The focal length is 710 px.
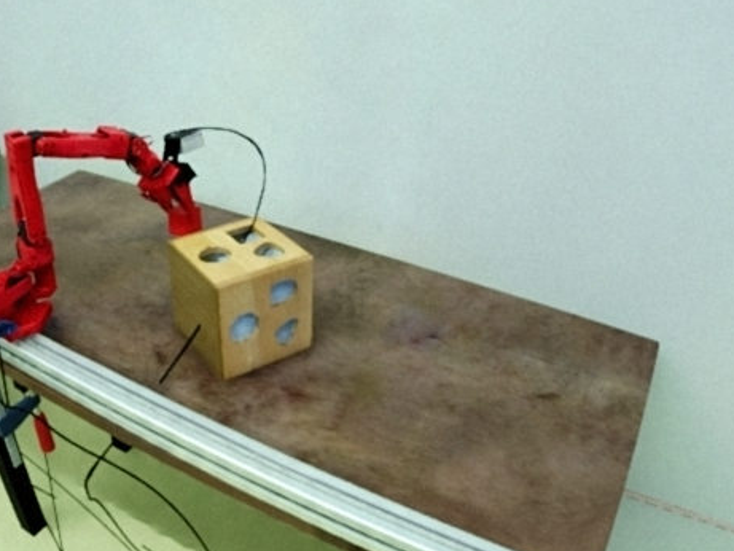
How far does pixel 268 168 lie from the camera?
123.0cm

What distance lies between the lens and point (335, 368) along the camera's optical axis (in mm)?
905

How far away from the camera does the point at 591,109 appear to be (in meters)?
0.93

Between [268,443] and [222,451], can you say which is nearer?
[222,451]

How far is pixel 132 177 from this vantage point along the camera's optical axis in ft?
4.60

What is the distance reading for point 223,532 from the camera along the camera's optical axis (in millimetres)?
1522

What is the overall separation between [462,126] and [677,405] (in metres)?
0.56

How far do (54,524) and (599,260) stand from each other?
132.9 centimetres

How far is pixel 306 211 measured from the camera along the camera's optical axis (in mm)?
1234

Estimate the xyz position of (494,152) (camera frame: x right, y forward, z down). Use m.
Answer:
(0.189, 1.024, -0.183)

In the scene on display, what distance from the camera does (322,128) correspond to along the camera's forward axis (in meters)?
1.14

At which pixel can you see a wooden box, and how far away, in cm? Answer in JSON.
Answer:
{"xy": [250, 289], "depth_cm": 82.7}

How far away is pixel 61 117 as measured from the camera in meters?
1.43

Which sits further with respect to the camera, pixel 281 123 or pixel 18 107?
pixel 18 107

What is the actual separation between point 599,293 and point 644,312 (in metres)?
0.08

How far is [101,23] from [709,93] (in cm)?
108.5

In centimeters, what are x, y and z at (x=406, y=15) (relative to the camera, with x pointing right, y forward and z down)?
(5.9, 98.9, -38.3)

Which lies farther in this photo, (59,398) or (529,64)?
(529,64)
